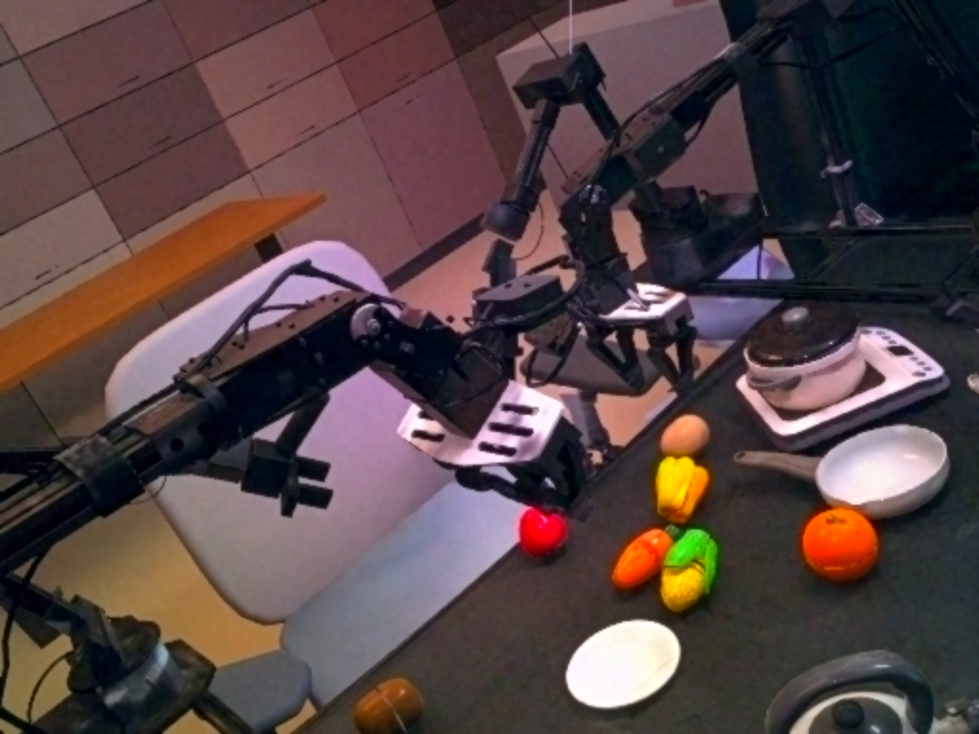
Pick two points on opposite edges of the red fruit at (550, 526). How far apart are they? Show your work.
Physical size ≈ 4.0 cm
Edge pixels: (529, 534), (565, 522)
Size in pixels = √((565 − 529)² + (534 − 522)²) = 38 px
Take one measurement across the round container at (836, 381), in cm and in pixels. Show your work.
Physical size ≈ 11.8 cm
Edge pixels: (749, 387), (863, 359)
Size in pixels = √((863 − 749)² + (387 − 359)²) = 117 px
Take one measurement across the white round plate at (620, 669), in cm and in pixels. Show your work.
Physical size ≈ 9.9 cm
Edge pixels: (567, 683), (679, 646)
Size in pixels = √((679 − 567)² + (683 − 646)²) = 118 px
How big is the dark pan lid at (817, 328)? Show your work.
Physical size ≈ 11.4 cm
Edge pixels: (747, 352), (858, 315)
Size in pixels = √((858 − 747)² + (352 − 315)²) = 117 px
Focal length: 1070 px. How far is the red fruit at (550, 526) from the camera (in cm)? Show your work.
Depth = focal length × physical size / size in pixels = 1070 × 4.0 / 38 = 112.6 cm
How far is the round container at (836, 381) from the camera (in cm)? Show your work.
Depth = focal length × physical size / size in pixels = 1070 × 11.8 / 117 = 107.9 cm
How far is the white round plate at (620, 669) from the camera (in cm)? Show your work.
Depth = focal length × physical size / size in pixels = 1070 × 9.9 / 118 = 89.8 cm
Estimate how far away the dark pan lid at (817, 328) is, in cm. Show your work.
Depth = focal length × physical size / size in pixels = 1070 × 11.4 / 117 = 104.3 cm
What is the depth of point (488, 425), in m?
0.690
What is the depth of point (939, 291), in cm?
121.8
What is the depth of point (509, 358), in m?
1.314
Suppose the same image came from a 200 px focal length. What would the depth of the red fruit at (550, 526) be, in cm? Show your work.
Depth = focal length × physical size / size in pixels = 200 × 4.0 / 38 = 21.1 cm
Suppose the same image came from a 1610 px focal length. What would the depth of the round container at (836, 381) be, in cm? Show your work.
Depth = focal length × physical size / size in pixels = 1610 × 11.8 / 117 = 162.4 cm
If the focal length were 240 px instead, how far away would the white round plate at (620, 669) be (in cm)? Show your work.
Depth = focal length × physical size / size in pixels = 240 × 9.9 / 118 = 20.1 cm
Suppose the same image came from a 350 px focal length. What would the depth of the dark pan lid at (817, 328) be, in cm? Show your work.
Depth = focal length × physical size / size in pixels = 350 × 11.4 / 117 = 34.1 cm
